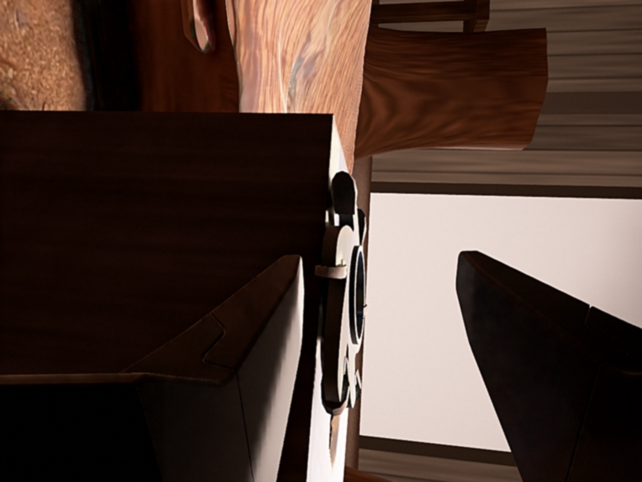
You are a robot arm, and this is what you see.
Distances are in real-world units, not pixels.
Query: Please give distance of the spot at <189, 405> from the spot at <96, 341>.
Result: approx. 11.3 cm
Query: For this photo, is the spot at <96, 341> or the spot at <74, 397> closer to the camera?
Result: the spot at <74, 397>
Query: Which is nearest the camera out of the spot at <189, 405> and the spot at <350, 78>?
Result: the spot at <189, 405>
Query: in the picture how much farther away the spot at <152, 218> is than the spot at <223, 355>
Result: approx. 9.4 cm
Query: What depth does the camera see the spot at <66, 221> at?
Result: approx. 16.2 cm
Query: How far would I have to move to get from the spot at <152, 218> to the spot at <223, 355> in a straight line?
Result: approx. 10.6 cm
